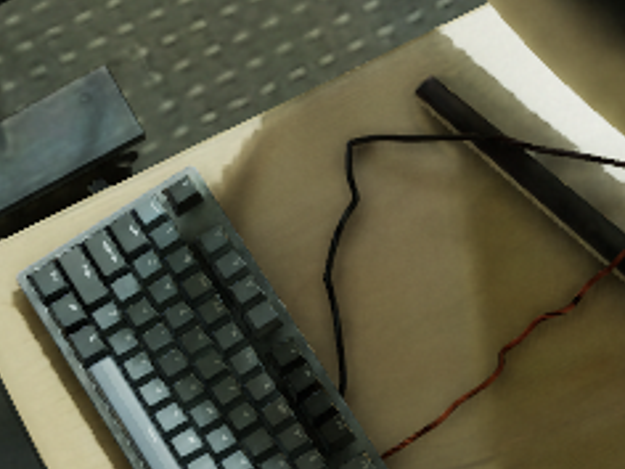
Input: Please tell me the depth of pixel 512,282 as seen from the camera. I need it in m. Answer in JSON.
Output: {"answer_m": 2.61}
Input: Depth reading at pixel 178,388 in m? Answer in JSON.
Output: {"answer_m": 2.57}
Input: What's the depth of pixel 91,441 in this frame in m? Answer in JSON.
Output: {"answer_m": 2.60}
Input: Pixel 67,271 is how far from the camera in m? Answer in JSON.
Output: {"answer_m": 2.59}
Input: Would pixel 350,369 be more than 4.7 meters from the camera in this shot? Answer in JSON.
Output: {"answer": false}
